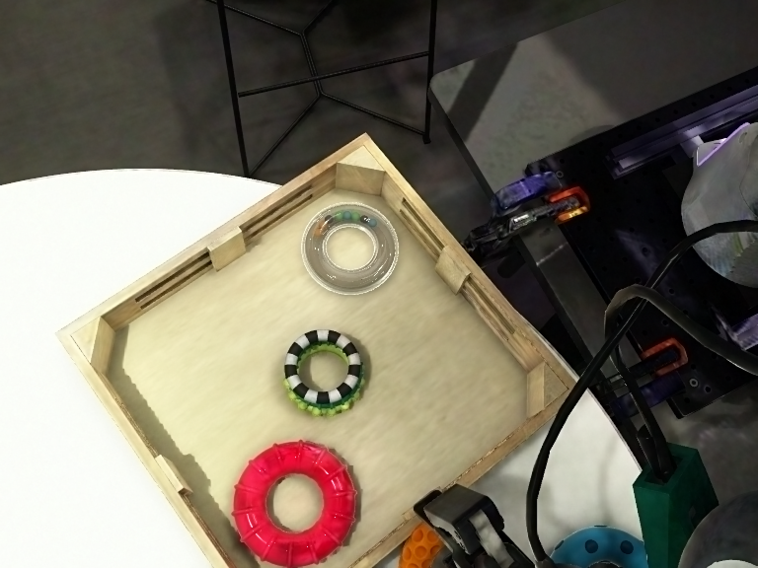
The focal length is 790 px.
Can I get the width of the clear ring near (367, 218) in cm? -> 8.4 cm.
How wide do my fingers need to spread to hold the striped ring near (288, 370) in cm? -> 6.0 cm.
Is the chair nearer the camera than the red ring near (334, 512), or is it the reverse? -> The red ring.
